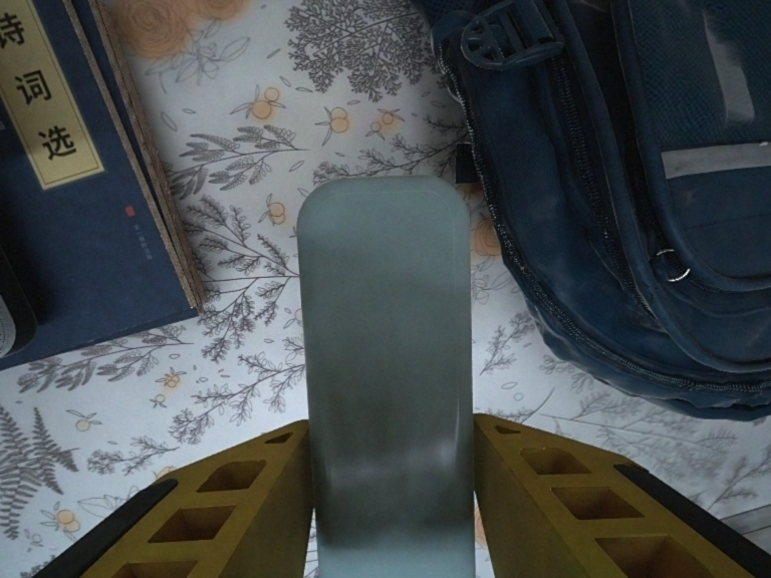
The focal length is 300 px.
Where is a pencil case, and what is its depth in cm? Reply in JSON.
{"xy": [356, 323], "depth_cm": 7.1}
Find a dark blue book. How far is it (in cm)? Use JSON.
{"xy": [120, 98], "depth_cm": 15.6}
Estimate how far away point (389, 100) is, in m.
0.19
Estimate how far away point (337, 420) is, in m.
0.07
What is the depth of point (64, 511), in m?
0.20
